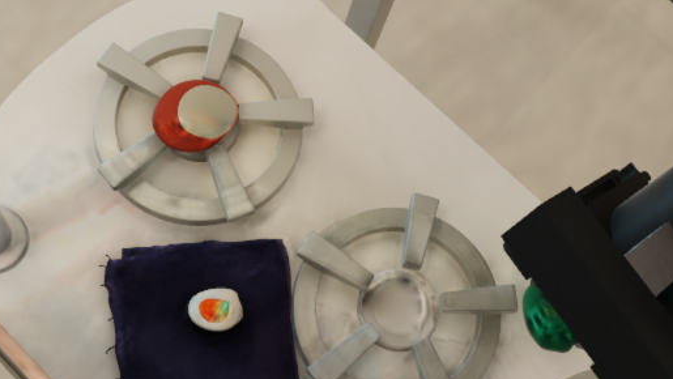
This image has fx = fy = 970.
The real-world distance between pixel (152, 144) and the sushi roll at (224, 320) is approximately 11.8 cm.
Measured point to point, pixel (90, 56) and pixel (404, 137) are 20.9 cm apart.
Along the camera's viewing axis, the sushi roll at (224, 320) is 55.3 cm out.
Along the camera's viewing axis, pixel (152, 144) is 58.9 cm out.
